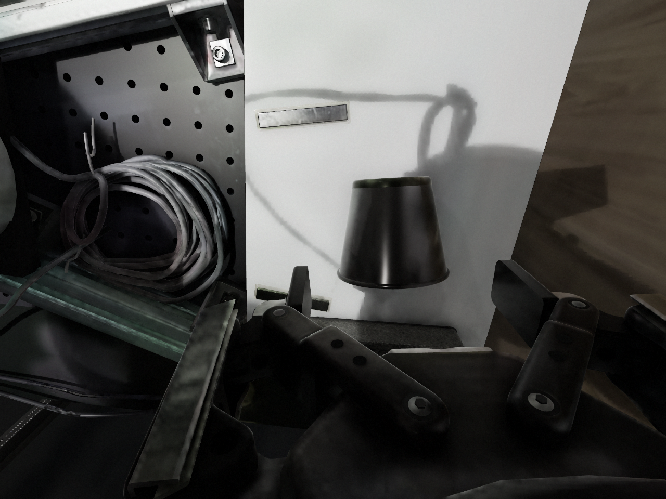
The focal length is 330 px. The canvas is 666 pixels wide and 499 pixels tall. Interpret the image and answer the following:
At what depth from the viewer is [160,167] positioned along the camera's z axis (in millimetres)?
263

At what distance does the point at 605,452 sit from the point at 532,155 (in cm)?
20.6

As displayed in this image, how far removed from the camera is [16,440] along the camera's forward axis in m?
0.92

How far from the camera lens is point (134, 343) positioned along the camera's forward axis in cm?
30.1

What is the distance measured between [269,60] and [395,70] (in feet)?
0.26

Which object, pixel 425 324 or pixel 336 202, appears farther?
pixel 425 324

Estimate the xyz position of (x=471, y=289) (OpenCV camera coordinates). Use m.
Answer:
(0.109, 0.032, 0.263)

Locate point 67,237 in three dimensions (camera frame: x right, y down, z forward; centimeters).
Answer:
(-22.7, -1.0, 28.6)

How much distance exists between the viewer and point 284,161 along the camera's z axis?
0.23 metres

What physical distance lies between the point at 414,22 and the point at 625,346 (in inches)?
7.70

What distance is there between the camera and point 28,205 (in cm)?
26.4

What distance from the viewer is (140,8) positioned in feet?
0.68

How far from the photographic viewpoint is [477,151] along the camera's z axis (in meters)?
0.23

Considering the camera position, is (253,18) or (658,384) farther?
(253,18)

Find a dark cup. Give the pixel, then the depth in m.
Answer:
[383, 225], 0.187 m

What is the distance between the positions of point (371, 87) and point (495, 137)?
89 mm

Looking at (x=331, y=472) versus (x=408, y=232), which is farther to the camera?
(x=408, y=232)

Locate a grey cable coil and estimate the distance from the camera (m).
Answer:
(87, 186), 0.268 m

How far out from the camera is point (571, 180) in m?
0.45
